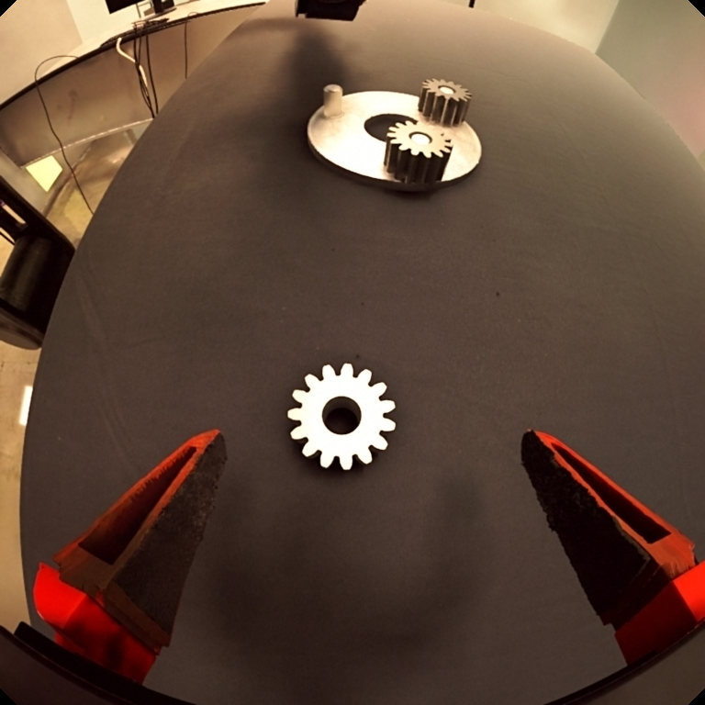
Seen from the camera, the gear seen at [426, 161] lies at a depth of 6.8 in.
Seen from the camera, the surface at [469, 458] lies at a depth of 5.8 in.
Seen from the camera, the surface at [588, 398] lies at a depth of 6.3 in.
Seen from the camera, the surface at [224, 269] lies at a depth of 7.0 in.
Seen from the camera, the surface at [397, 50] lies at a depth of 12.0 in.
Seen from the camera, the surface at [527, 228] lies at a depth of 7.8 in.
